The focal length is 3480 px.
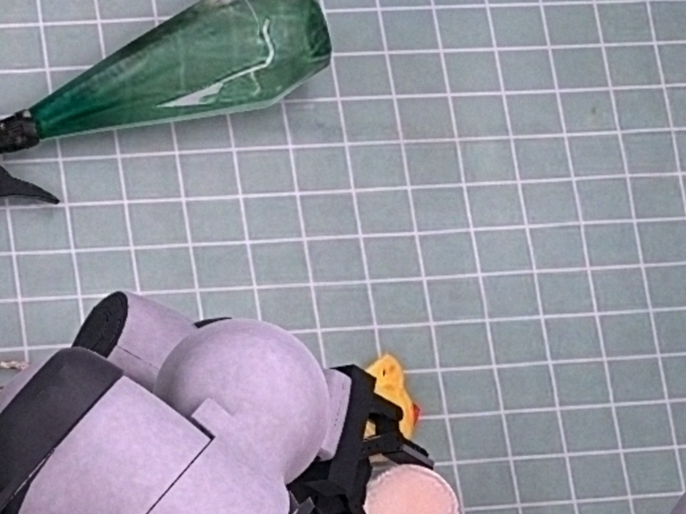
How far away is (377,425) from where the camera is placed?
2627 mm

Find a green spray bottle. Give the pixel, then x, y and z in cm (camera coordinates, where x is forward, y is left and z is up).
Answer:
[206, 61], at (270.2, 10.6, 15.2)

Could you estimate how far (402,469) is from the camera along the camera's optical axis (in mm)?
2631

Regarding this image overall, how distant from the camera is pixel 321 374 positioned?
82.87 inches

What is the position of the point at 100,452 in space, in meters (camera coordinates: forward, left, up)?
(1.965, 0.137, -0.111)

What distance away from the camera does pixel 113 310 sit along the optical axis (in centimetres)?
241.8

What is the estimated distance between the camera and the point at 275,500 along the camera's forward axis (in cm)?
200.8

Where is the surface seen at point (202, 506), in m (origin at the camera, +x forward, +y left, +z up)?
(1.968, 0.080, -0.141)

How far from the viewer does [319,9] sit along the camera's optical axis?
2729 mm

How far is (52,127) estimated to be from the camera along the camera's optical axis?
2.699 m

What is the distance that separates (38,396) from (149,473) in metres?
0.077

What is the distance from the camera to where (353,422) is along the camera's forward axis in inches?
98.03
